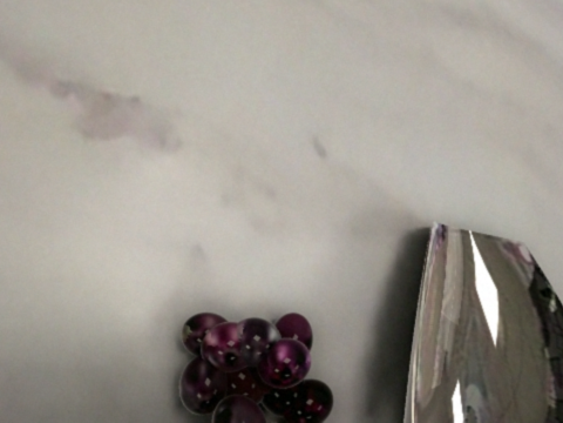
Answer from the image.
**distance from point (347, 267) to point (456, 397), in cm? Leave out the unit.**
8.2

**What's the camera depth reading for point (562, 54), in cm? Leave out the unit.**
29.9

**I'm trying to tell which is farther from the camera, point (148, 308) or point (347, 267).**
point (347, 267)

